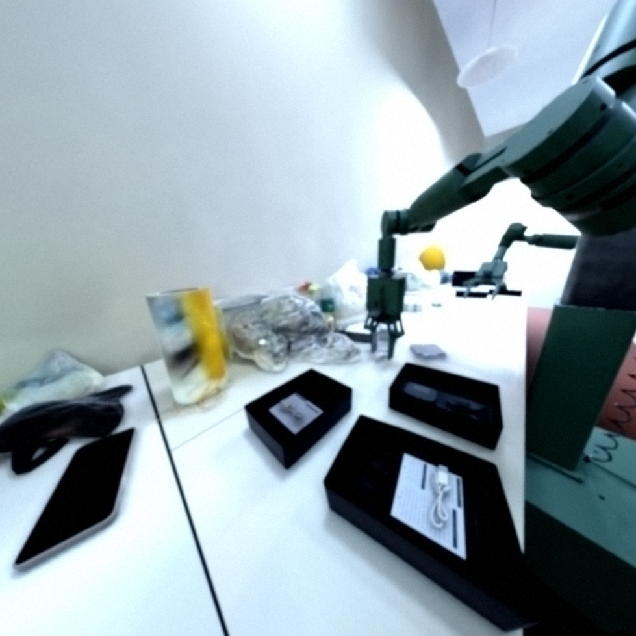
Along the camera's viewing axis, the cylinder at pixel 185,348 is 16.1 inches out.
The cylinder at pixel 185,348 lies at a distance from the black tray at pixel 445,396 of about 21.7 inches.
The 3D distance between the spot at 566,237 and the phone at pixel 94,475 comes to 59.5 inches.
